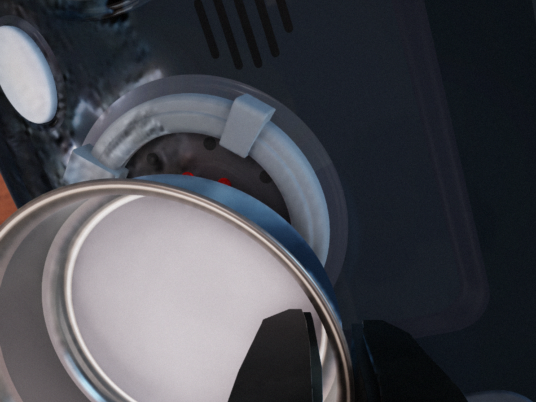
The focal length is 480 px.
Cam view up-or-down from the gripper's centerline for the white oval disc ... up
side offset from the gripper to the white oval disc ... 9 cm left
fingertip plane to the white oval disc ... 5 cm
